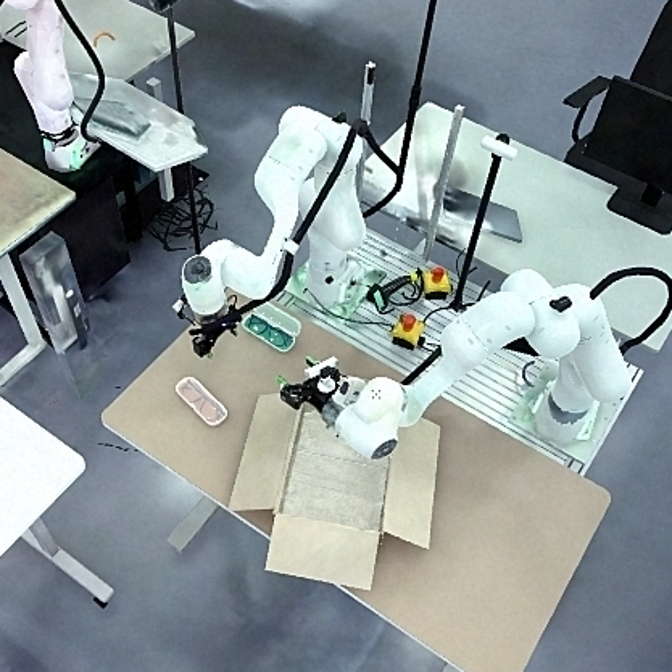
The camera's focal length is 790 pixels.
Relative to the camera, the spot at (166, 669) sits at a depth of 8.3 feet.
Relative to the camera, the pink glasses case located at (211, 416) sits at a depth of 6.7 feet.
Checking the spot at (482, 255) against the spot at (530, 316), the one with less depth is the spot at (530, 316).
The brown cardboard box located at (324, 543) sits 5.9 feet from the camera.
